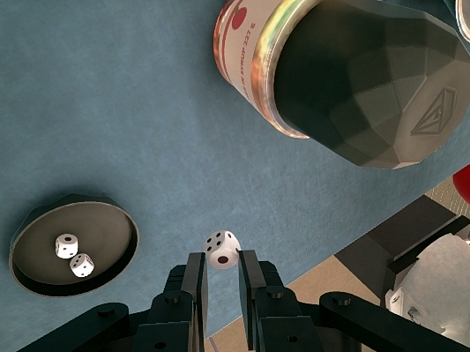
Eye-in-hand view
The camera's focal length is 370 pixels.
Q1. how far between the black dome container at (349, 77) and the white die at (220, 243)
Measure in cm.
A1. 8.5 centimeters

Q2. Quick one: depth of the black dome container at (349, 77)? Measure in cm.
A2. 14.9 centimeters

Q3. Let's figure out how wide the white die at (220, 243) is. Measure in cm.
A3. 1.6 centimeters

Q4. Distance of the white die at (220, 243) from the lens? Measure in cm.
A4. 14.7 centimeters

